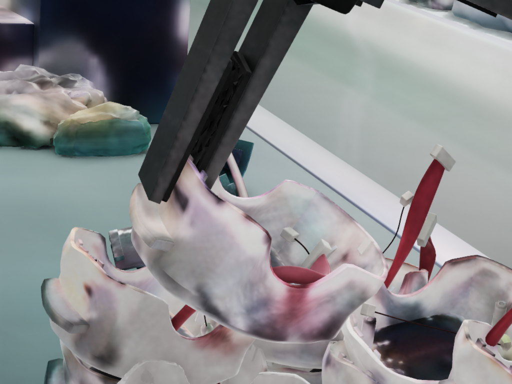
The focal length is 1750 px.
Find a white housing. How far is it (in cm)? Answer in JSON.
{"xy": [304, 241], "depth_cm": 63.7}
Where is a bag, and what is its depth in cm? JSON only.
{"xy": [111, 128], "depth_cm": 139.8}
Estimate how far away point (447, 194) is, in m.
1.35
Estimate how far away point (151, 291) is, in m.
0.74
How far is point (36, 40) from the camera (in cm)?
148.5
